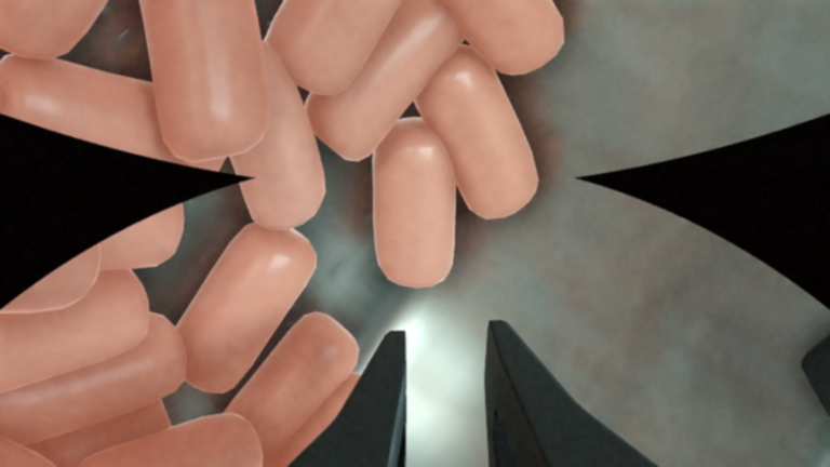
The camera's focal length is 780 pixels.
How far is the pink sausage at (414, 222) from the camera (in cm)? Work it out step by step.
True size ≈ 3.9 cm
Edge pixels: (412, 116), (416, 288)
Apparent size = √((416 - 412)² + (288 - 116)²) = 172 px
Depth = focal length · true size / apparent size = 780 · 3.9 / 172 = 17.7 cm
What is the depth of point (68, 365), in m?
0.141
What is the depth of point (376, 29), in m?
0.146
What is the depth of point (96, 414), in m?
0.151
